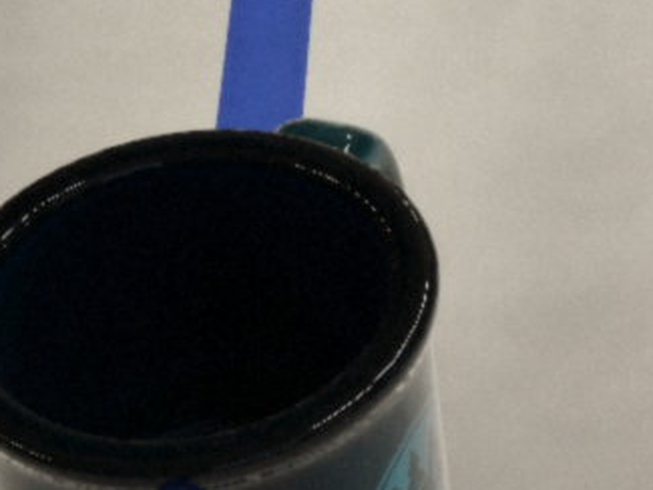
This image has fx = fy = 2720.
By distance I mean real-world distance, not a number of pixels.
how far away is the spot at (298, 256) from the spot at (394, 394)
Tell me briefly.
Close to 7.0 cm.

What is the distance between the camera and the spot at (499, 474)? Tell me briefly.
Roughly 63.0 cm from the viewpoint.

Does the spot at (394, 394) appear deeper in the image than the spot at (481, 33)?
No.

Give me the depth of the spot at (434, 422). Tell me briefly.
Depth: 56.4 cm.

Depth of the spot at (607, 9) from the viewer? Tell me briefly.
Estimated at 76.0 cm.

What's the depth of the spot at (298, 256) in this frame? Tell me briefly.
About 59.4 cm from the camera.

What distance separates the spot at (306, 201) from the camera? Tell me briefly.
Estimated at 58.1 cm.

